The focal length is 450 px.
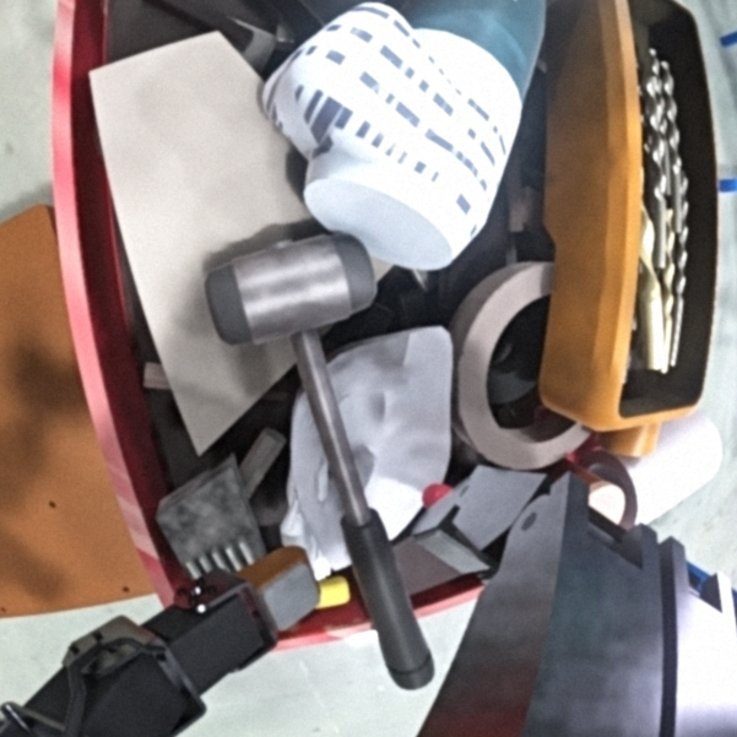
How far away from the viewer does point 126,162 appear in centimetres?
12.9

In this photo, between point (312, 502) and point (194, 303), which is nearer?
point (194, 303)

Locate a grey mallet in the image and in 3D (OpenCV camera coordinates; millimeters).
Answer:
[252, 310], at (-37, -18, 139)

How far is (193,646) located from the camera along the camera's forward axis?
127 mm

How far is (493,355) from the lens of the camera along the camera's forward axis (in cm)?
26.8

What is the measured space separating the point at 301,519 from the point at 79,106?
21.5 centimetres

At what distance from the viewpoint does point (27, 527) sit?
518mm

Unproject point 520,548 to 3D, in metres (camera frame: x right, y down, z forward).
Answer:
(0.031, 0.039, 0.086)

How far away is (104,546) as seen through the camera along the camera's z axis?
0.553m

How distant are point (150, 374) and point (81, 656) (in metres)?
0.127

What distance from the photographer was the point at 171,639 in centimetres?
12.4

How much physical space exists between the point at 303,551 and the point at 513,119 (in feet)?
0.604

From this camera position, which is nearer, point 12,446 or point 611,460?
point 611,460

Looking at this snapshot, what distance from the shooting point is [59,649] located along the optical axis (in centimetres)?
92.1

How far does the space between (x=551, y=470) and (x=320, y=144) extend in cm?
20.3

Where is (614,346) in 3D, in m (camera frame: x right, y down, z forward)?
(0.099, -0.004, 0.162)

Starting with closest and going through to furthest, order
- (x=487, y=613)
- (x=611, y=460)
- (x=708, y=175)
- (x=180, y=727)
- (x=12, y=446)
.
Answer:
(x=487, y=613), (x=180, y=727), (x=708, y=175), (x=611, y=460), (x=12, y=446)

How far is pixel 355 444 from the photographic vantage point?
0.628 ft
